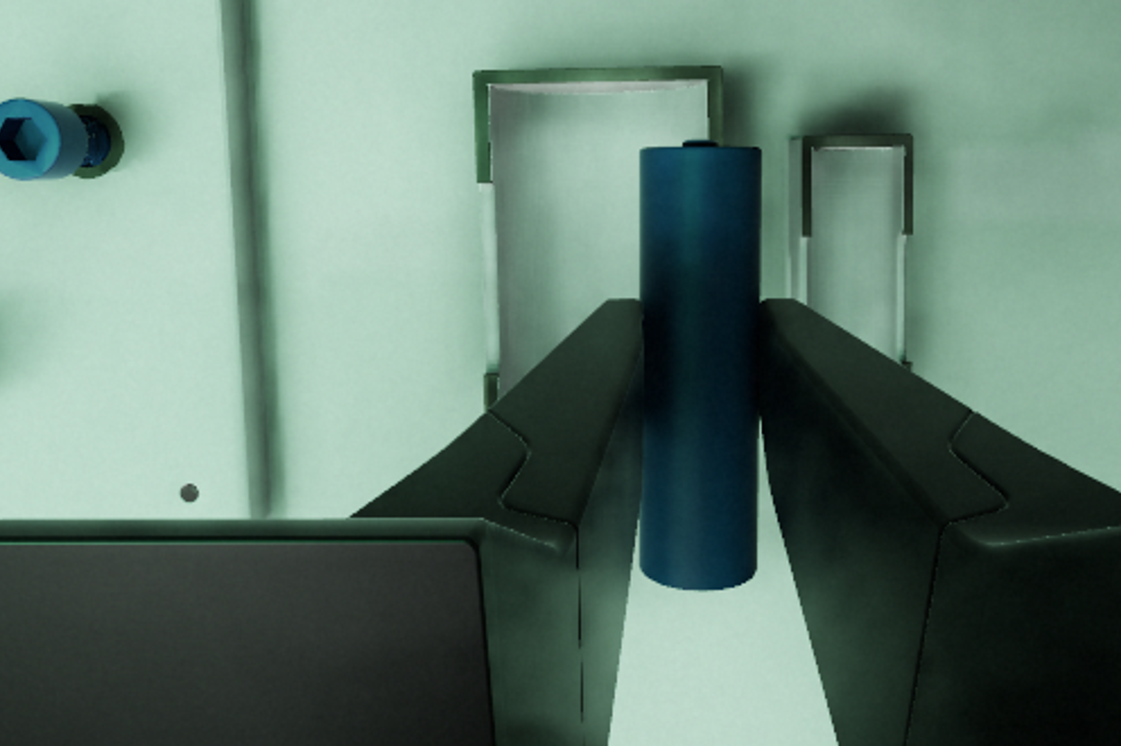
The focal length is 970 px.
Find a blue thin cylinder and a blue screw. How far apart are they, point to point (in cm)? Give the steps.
Blue thin cylinder: at (683, 530), depth ≈ 10.7 cm
Blue screw: at (59, 150), depth ≈ 14.6 cm
Gap in the image plane ≈ 10.3 cm
Depth gap = 14.6 - 10.7 = 3.9 cm
Distance = √(gap in the image plane² + depth gap²) = √(10.3² + 3.9²) = 11.0 cm
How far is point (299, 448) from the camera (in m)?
0.177
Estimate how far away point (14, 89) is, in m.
0.162
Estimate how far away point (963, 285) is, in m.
0.174
